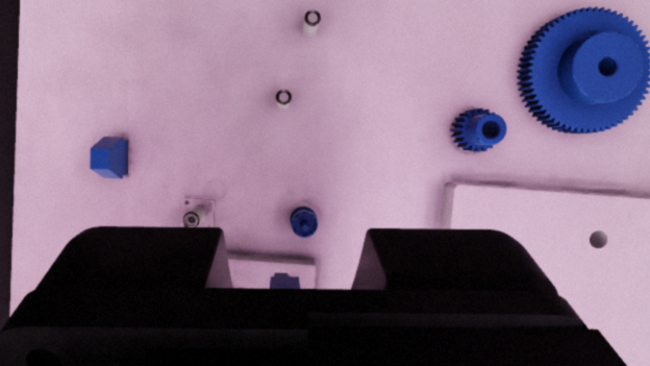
Looking at the picture, what's the actual width of the small blue gear at (472, 122)?
=> A gripper closing on the small blue gear at (472, 122) needs an opening of about 1.0 inches.
How wide does the large blue gear at (577, 74) measure?
=> The physical width of the large blue gear at (577, 74) comes out to 2.4 inches.
